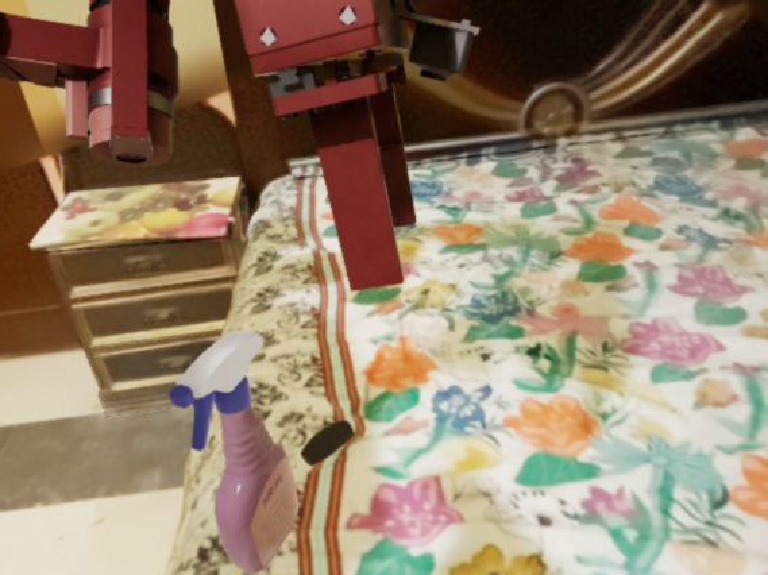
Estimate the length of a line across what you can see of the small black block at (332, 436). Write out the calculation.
True size: about 7.0 cm
Edge pixels: (303, 459), (350, 423)
Size in the image = sqrt((350 - 303)^2 + (459 - 423)^2) = 59 px
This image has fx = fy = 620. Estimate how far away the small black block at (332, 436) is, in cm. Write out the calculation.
Depth = focal length * true size / size in the image = 620 * 7.0 / 59 = 73.6 cm
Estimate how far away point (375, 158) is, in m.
0.234
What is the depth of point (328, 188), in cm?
24.2
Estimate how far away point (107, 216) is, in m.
1.335
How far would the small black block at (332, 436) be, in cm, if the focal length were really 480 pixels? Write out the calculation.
Depth = focal length * true size / size in the image = 480 * 7.0 / 59 = 56.9 cm
